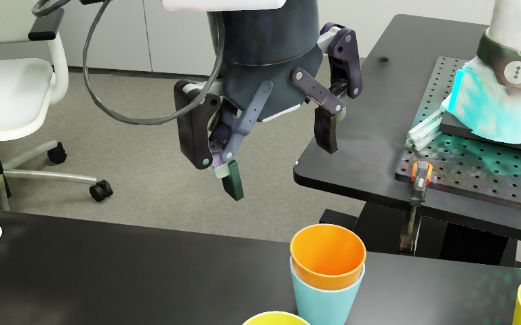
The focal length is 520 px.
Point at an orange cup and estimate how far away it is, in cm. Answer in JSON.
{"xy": [317, 244], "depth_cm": 58.3}
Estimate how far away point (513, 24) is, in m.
0.71
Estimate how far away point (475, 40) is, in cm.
121.3
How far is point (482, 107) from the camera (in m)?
0.79
